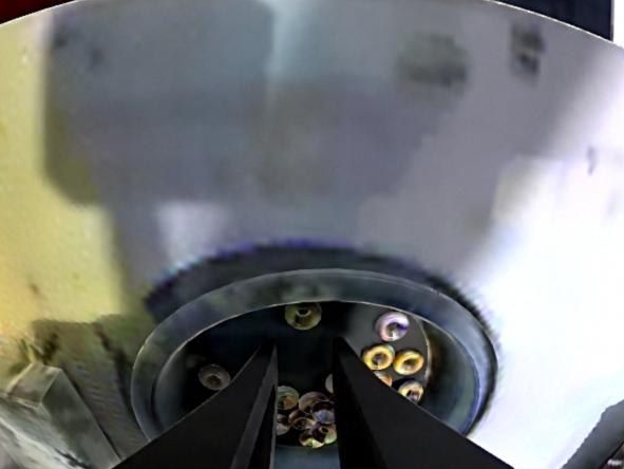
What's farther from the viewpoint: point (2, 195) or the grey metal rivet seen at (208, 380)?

The grey metal rivet seen at (208, 380).

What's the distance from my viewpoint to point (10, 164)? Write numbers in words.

Seven centimetres.

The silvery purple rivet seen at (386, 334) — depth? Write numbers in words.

Eleven centimetres.

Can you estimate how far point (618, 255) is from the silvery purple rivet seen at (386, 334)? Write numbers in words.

Eight centimetres.

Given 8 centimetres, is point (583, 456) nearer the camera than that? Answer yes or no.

No.

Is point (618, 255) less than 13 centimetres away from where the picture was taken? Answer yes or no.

Yes.

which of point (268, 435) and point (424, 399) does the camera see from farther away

Point (424, 399).

